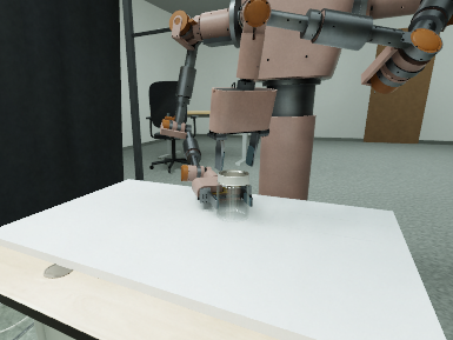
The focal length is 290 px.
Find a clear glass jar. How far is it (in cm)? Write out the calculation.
Location: (239, 207)
Opposite edges: (232, 186), (232, 222)
Span in the image = 222 - 186 = 36 px
Physical span ≈ 8.3 cm
Distance from the camera = focal length · physical span / span in the image = 290 · 8.3 / 36 = 66.9 cm
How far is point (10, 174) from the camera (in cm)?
150.2
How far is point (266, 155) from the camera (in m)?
1.005
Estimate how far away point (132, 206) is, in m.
0.778
